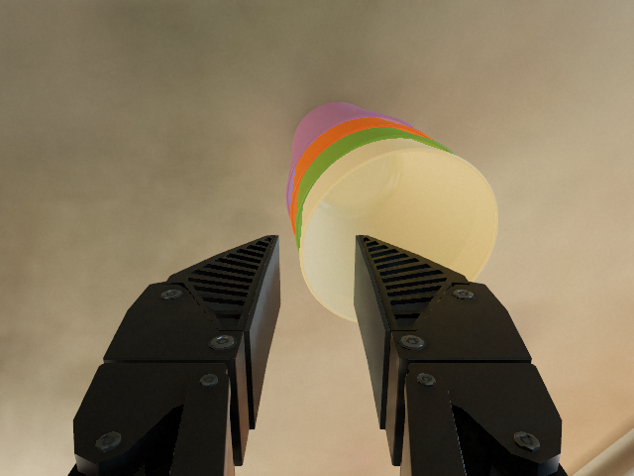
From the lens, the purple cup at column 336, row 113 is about 20.5 centimetres away.
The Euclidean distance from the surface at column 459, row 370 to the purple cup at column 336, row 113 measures 16.0 centimetres.
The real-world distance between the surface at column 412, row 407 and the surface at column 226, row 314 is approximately 4.6 centimetres.
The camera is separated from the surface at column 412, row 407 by 6.0 centimetres.
